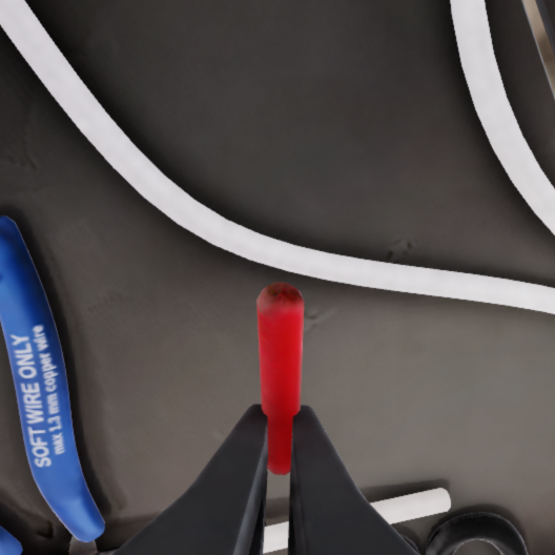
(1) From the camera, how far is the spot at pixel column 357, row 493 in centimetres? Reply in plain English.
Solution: Approximately 8.0 centimetres.
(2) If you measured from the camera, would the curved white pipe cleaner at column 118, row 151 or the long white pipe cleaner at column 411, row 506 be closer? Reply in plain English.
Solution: the curved white pipe cleaner
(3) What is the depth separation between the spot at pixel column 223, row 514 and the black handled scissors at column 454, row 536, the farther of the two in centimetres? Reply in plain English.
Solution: Estimated 12.5 centimetres.
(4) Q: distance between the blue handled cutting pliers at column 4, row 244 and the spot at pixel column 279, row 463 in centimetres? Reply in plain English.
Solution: Around 8.4 centimetres, point to point.
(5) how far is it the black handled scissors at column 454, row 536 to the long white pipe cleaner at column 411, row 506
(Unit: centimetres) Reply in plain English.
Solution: ~1.9 centimetres
